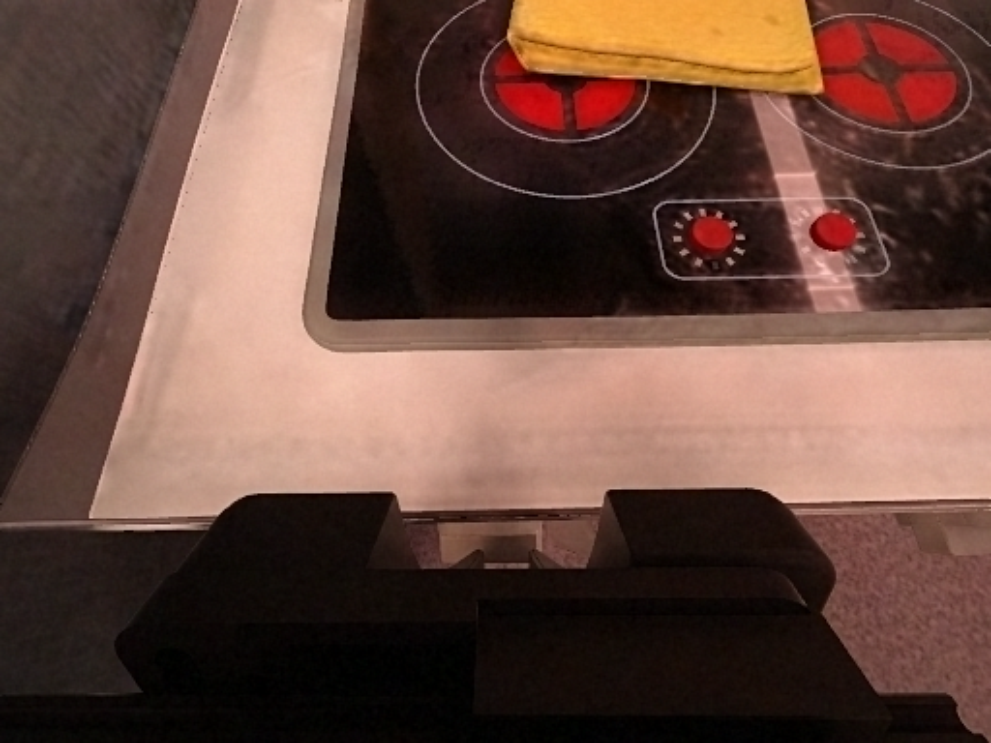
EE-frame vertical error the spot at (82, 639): Down by 63 mm.
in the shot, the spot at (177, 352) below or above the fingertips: Above.
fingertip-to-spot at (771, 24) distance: 212 mm.
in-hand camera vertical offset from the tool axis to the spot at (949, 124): Up by 136 mm.
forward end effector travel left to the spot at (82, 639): 8 mm.
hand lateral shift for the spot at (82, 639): Left by 186 mm.
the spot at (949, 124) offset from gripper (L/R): Right by 149 mm.
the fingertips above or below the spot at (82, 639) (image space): Above.
